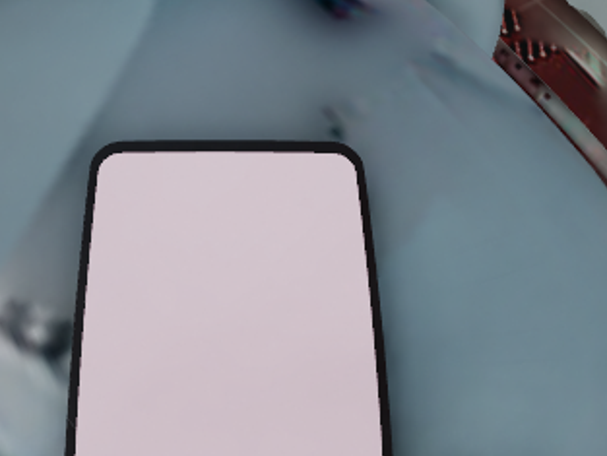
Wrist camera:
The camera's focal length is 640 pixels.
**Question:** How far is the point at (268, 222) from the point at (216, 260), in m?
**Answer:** 0.020 m

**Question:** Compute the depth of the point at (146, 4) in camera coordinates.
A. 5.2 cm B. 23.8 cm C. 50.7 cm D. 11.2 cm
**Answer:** B

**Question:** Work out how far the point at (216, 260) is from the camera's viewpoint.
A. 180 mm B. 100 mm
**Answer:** A

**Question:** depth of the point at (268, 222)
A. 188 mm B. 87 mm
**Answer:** A

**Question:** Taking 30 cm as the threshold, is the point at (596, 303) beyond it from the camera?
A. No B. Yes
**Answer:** A

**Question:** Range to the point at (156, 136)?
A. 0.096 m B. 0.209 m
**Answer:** B

